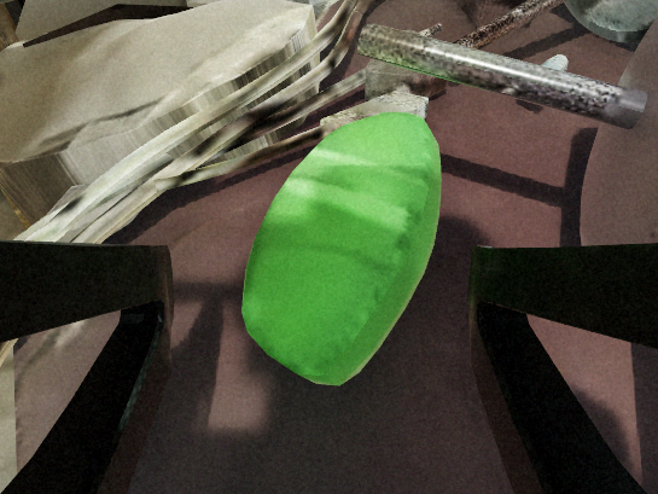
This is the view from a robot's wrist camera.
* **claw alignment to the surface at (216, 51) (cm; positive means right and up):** (-3.4, 4.5)
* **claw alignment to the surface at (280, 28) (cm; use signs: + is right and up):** (-1.3, 5.4)
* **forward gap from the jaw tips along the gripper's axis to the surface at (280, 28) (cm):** 9.9
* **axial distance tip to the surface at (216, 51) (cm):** 8.7
